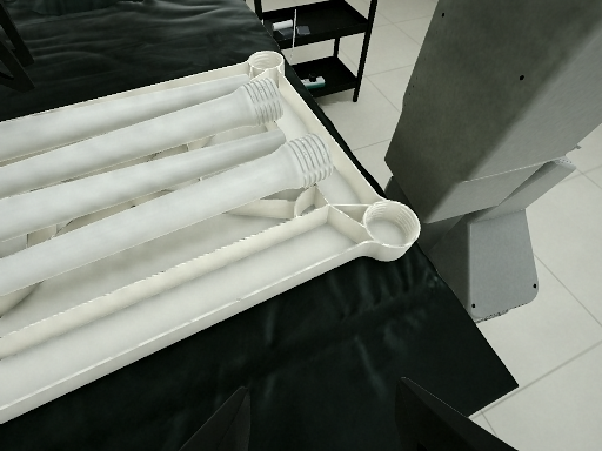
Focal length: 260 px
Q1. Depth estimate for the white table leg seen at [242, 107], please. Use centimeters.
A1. 32.1 centimeters.

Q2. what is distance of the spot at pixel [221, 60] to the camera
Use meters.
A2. About 0.515 meters.

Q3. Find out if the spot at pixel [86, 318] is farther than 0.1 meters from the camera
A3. yes

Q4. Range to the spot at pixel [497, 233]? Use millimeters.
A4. Close to 651 millimeters.

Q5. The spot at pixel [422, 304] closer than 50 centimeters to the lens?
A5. yes

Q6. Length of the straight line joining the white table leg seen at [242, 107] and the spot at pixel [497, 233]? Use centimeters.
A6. About 66.9 centimeters.

